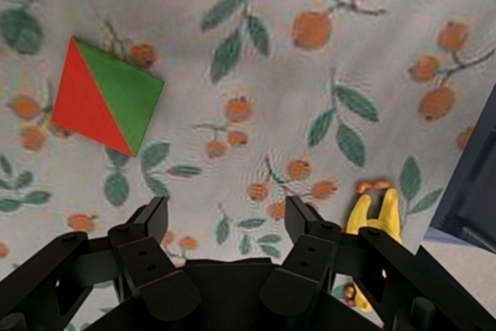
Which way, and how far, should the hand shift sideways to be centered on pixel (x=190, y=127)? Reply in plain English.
The left-right offset of pixel (x=190, y=127) with respect to the end effector is 3.0 centimeters left.
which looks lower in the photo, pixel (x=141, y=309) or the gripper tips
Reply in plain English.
In the photo, pixel (x=141, y=309) appears lower than the gripper tips.
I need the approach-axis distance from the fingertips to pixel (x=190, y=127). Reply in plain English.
Counting only the direction the gripper points, pixel (x=190, y=127) is ahead of the jaw tips by 6.3 centimeters.
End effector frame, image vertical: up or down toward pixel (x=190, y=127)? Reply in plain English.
In this camera frame, the fingers aim at pixel (x=190, y=127) once they move up.
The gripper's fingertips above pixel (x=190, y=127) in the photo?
No.
